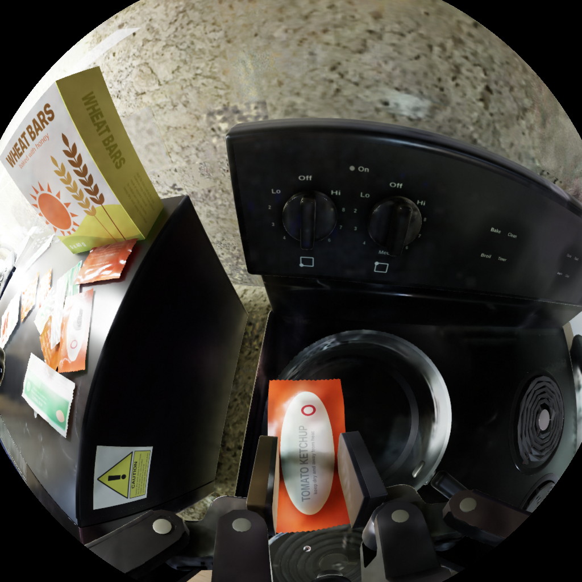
- range to the sachet near (109, 258): 15.6 cm
- range to point (321, 350): 26.1 cm
- range to the stove knob near (311, 225): 16.5 cm
- range to point (85, 338): 11.7 cm
- range to point (276, 445): 6.8 cm
- range to point (168, 482): 15.5 cm
- camera-to-point (91, 216) distance: 13.7 cm
